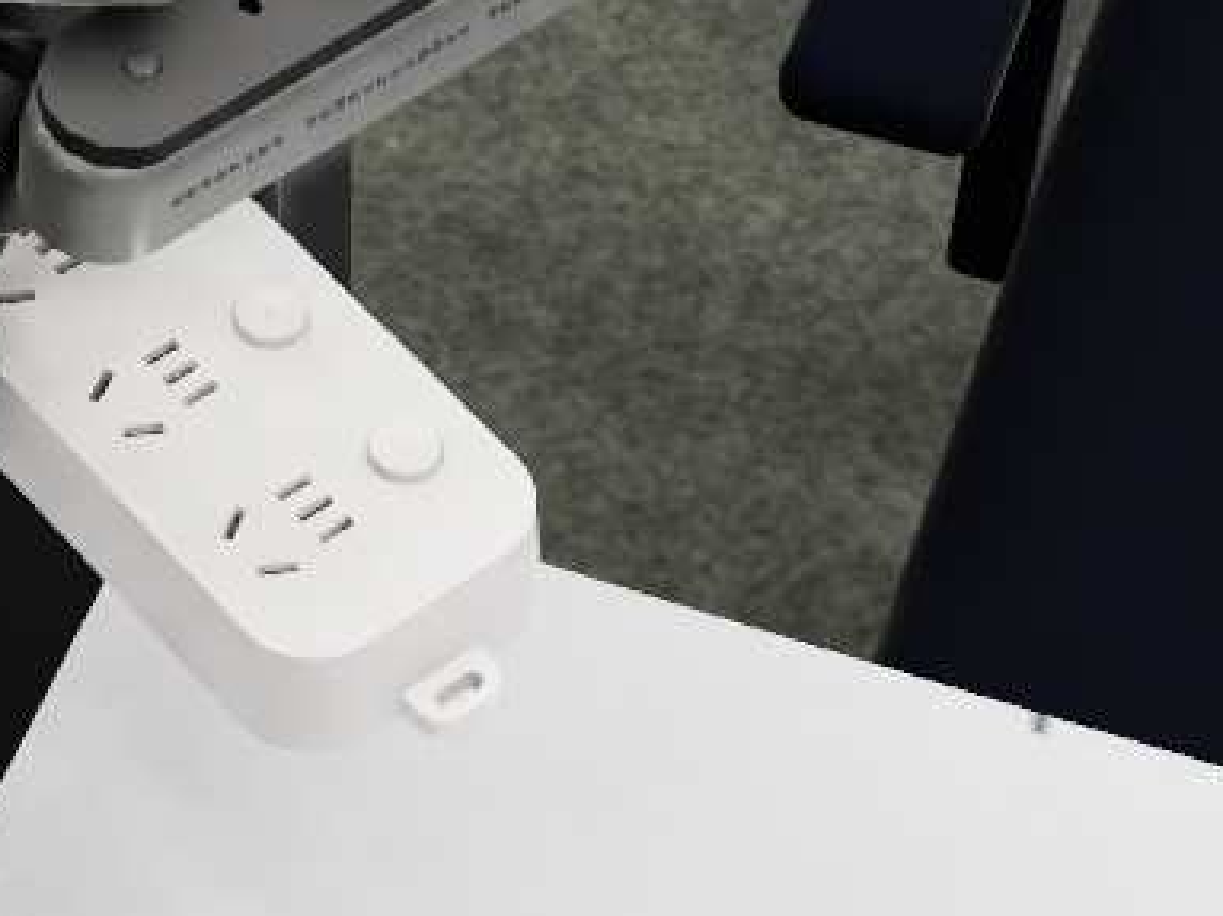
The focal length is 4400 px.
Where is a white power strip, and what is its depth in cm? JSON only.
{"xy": [368, 531], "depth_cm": 83.7}
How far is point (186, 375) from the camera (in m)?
0.86
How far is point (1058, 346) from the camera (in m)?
1.38
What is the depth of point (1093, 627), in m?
1.31
